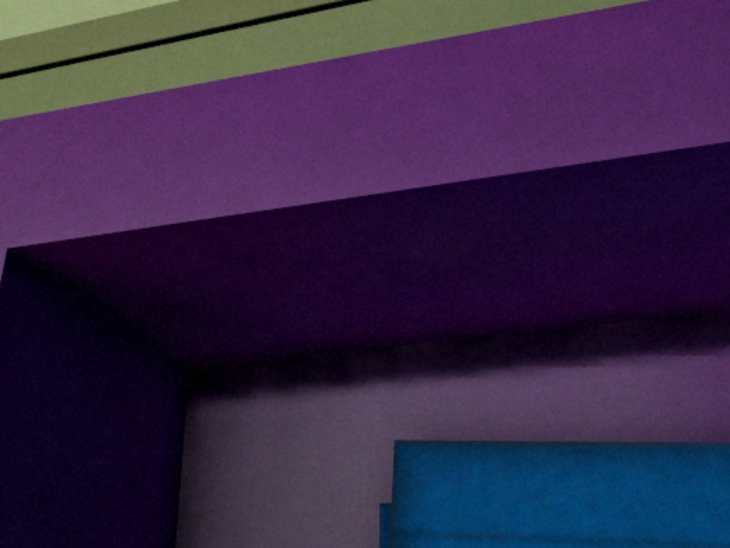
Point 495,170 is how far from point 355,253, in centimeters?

2.5 cm

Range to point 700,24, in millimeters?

84 mm

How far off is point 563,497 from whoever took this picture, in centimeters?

10.7 cm

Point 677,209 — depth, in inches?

3.5 in

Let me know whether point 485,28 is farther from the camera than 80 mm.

yes

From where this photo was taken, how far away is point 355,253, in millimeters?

98 mm

